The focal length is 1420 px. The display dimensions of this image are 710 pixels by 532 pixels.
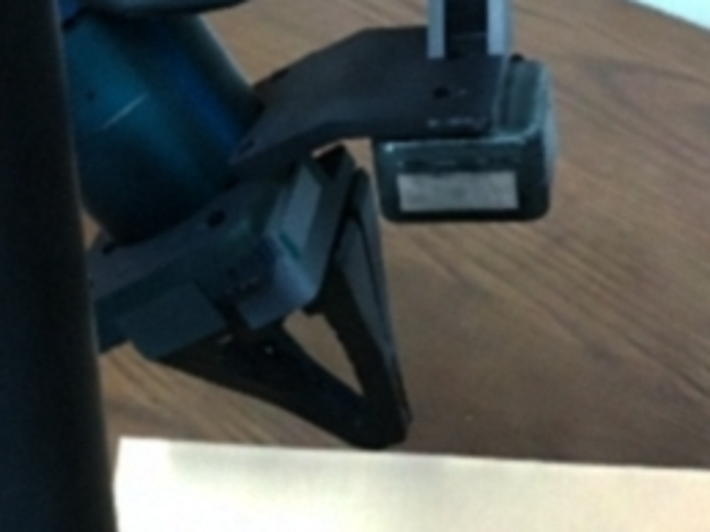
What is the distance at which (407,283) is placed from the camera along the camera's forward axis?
796mm

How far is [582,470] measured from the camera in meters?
0.406

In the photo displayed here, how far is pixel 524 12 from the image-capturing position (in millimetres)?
1049

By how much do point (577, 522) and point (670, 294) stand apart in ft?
1.354

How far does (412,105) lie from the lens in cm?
33.7

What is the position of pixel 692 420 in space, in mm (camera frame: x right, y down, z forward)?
(170, 79, 714)

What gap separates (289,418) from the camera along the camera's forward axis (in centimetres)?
70.8

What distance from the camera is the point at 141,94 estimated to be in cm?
34.9

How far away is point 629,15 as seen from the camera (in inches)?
41.30

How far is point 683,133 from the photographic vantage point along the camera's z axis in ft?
3.038

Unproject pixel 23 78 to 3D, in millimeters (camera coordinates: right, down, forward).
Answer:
(-41, -23, 175)

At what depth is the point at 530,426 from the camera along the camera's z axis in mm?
708

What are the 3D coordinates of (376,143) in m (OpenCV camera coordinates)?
(0.005, -0.029, 0.340)
